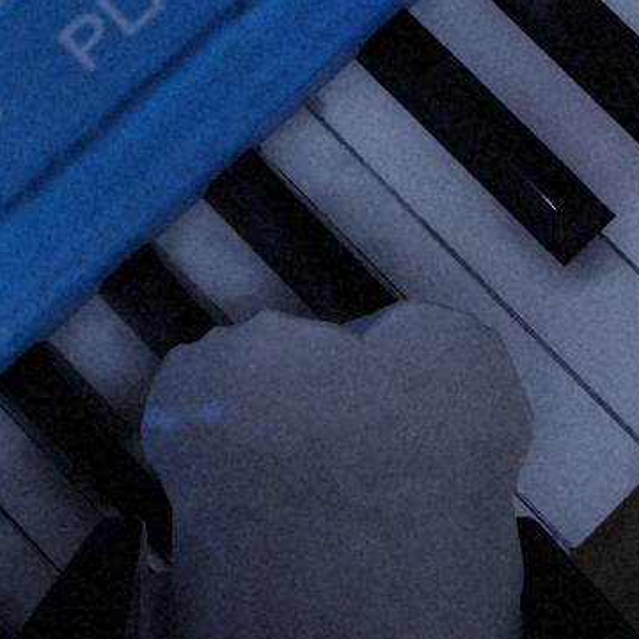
Input: Check whether the spot at pixel column 615, row 210 lies at a greater depth than the small white cylinder at column 348, row 524. Answer yes or no.
Output: Yes
Input: Straight-line distance, the spot at pixel column 615, row 210 to the small white cylinder at column 348, row 524?
Output: ~0.083 m
Input: From the camera's point of view, is the spot at pixel column 352, row 446 or the spot at pixel column 570, row 437 farther away?
Output: Probably the spot at pixel column 570, row 437.
Input: Looking at this photo, what's the depth of the spot at pixel column 457, row 316?
Output: It's about 0.093 m away.
Input: From the camera's point of view, is the spot at pixel column 7, row 291 more than 0.3 m away? Answer yes or no.
Output: No
Input: I'm wondering how far the spot at pixel column 352, row 446 is from the spot at pixel column 7, row 291.
Output: Around 0.065 m, point to point.
Input: how far away is the spot at pixel column 481, row 540 from the camera in this shot
Output: Its depth is about 0.091 m.
Input: Find the distance between the spot at pixel column 297, row 389 and the camera.
Output: It's roughly 0.087 m from the lens.
